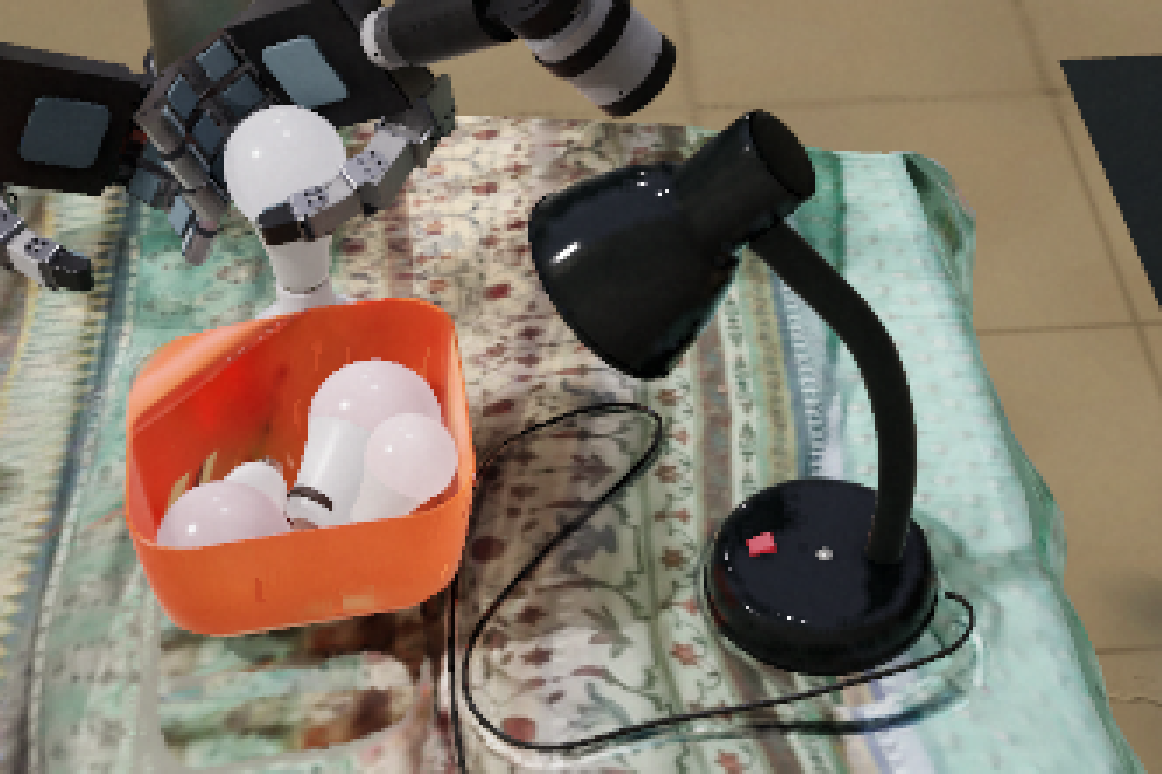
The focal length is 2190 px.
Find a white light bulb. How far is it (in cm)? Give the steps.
Position in the image: (253, 155)
Edge pixels: (231, 196), (325, 120)
Apparent size = sqrt((325 - 231)**2 + (196 - 120)**2) = 121 px
Real size ~ 8.3 cm
Depth = focal length * real size / apparent size = 2190 * 8.3 / 121 = 150.2 cm
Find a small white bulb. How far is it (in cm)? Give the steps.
Position in the image: (418, 450)
Edge pixels: (364, 462), (450, 481)
Apparent size = sqrt((450 - 364)**2 + (481 - 462)**2) = 88 px
Real size ~ 5.7 cm
Depth = focal length * real size / apparent size = 2190 * 5.7 / 88 = 141.9 cm
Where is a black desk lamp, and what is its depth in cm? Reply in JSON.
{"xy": [673, 239], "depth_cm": 127.1}
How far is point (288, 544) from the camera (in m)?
1.334
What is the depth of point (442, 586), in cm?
140.7
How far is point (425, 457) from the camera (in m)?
1.411
